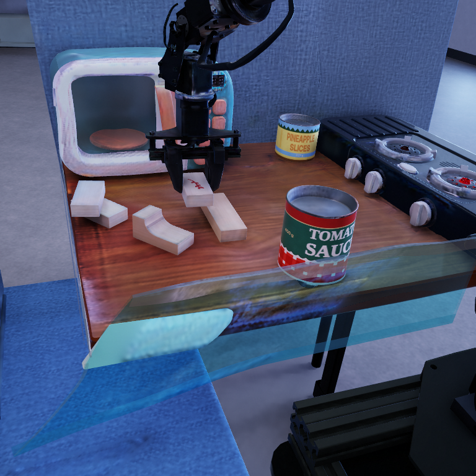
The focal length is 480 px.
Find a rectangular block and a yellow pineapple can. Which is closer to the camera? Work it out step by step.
Rectangular block: at (194, 188), depth ≈ 52.5 cm
Yellow pineapple can: at (301, 142), depth ≈ 73.3 cm
Comparison: 52.5 < 73.3
Answer: rectangular block
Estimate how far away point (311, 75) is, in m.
0.79
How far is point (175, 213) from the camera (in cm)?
57.9
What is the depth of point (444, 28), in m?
0.83
